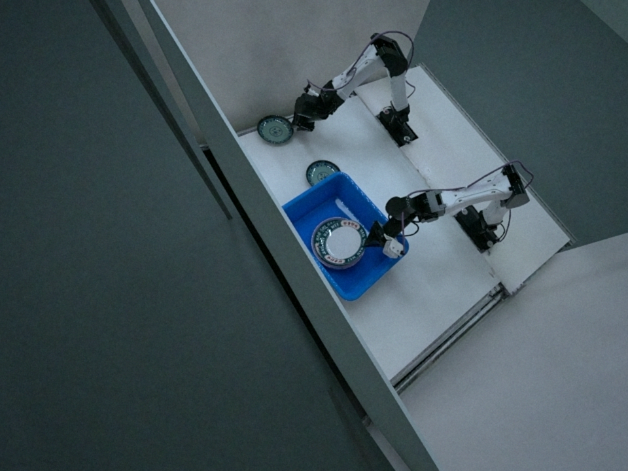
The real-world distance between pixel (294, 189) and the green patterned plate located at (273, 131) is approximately 292 millimetres.
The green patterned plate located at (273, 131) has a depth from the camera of 1126 millimetres.
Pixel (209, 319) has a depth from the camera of 1591 millimetres.
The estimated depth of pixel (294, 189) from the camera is 1041 millimetres.
